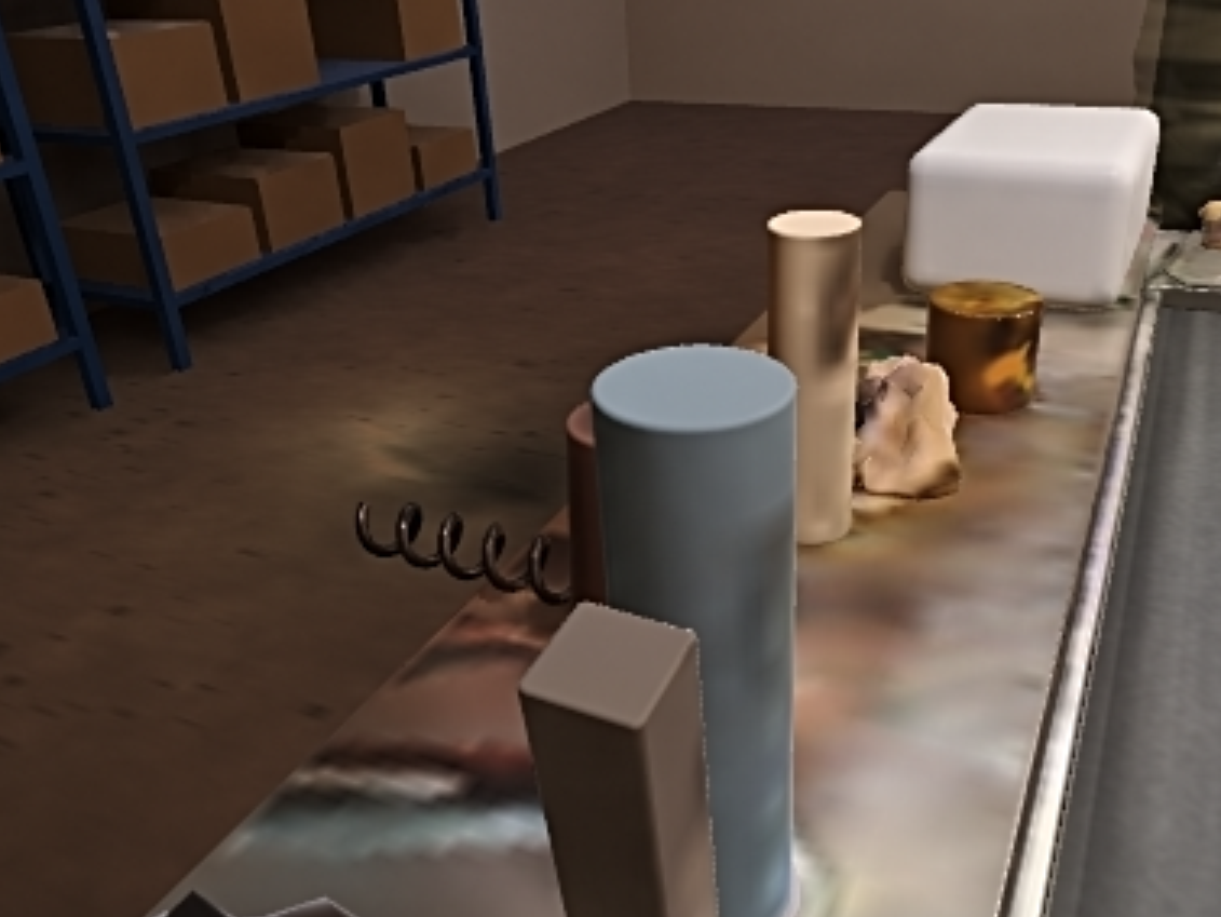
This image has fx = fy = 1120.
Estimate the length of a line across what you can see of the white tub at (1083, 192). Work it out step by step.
True span ~ 17.6 cm
Edges: (907, 188), (1146, 213)
Apparent span = sqrt((1146 - 907)**2 + (213 - 188)**2) = 240 px
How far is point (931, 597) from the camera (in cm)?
48.9
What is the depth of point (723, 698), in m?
0.285
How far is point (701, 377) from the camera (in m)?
0.273
